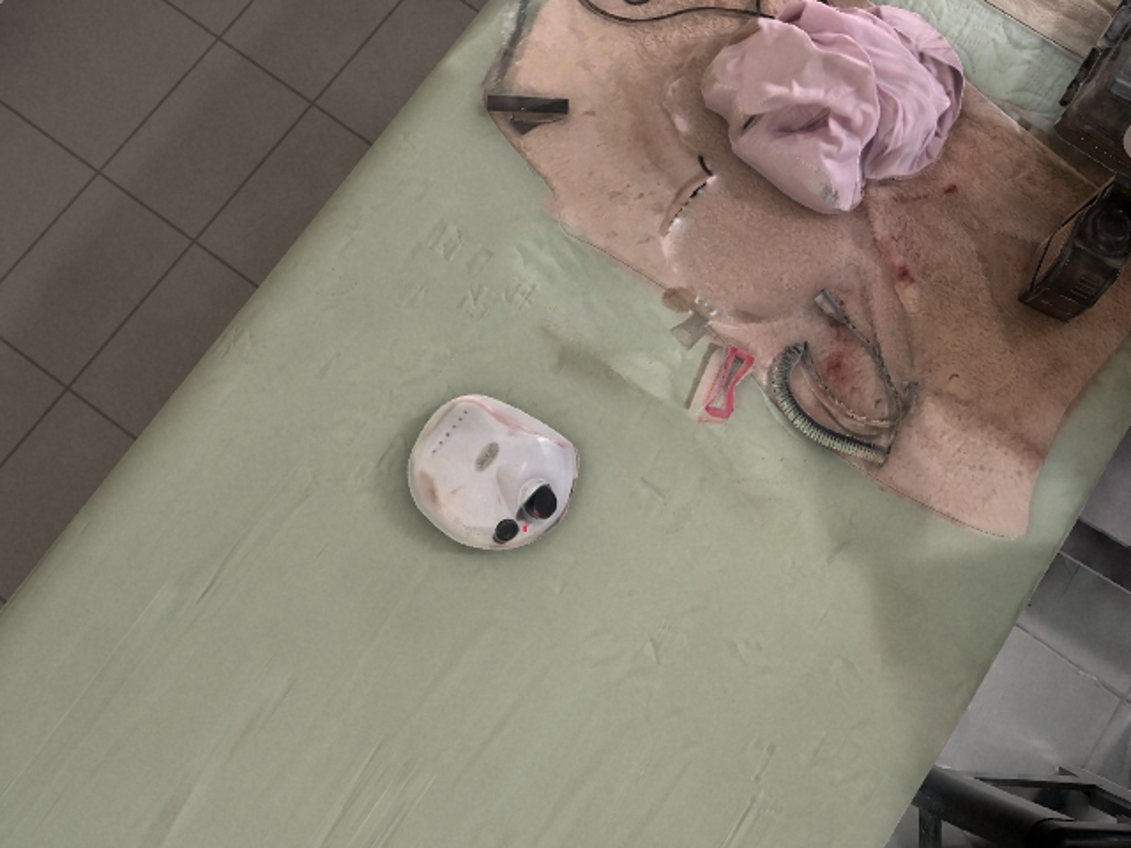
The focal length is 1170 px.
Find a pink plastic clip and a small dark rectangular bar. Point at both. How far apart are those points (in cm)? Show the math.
Pink plastic clip: at (728, 405), depth: about 111.8 cm
Small dark rectangular bar: at (554, 105), depth: about 116.1 cm
Offset in the image plane: about 34.2 cm
Depth offset = 116.1 - 111.8 = 4.3 cm
Distance = sqrt(offset in the image plane^2 + depth offset^2) = sqrt(34.2^2 + 4.3^2) = 34.5 cm
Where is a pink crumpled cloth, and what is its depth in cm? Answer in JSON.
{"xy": [831, 110], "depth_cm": 108.7}
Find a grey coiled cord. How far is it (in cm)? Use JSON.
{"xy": [781, 384], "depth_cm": 110.9}
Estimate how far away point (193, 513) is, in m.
1.074
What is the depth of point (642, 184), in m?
1.165
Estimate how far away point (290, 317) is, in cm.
112.0
